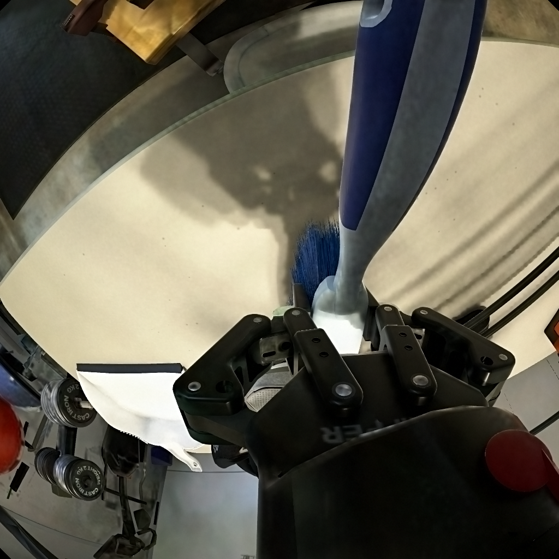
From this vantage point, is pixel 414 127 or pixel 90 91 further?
pixel 90 91

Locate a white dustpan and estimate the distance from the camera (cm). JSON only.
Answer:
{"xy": [138, 404], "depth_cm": 41.8}

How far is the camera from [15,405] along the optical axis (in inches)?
34.27

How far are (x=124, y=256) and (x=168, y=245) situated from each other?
0.175 feet

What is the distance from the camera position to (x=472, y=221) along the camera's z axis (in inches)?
8.19

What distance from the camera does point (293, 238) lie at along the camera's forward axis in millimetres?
223

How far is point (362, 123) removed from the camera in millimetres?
52

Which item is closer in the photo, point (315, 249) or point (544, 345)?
point (315, 249)

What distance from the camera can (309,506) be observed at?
33mm

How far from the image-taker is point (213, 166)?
186 millimetres

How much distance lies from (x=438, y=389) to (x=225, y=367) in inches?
2.94

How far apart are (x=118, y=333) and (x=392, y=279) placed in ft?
1.093

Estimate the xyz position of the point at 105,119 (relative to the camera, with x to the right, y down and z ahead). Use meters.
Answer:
(-0.742, -0.683, 0.825)

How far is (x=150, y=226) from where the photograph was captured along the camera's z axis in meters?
0.215

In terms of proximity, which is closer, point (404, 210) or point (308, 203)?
point (404, 210)

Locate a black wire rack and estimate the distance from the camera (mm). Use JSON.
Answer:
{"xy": [516, 289], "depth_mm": 202}

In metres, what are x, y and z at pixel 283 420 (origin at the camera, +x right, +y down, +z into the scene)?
(0.001, 0.041, 0.069)

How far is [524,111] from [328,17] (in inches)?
12.98

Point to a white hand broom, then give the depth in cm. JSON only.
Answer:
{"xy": [416, 113], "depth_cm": 4.3}

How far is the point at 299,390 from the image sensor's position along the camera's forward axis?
8.1 cm
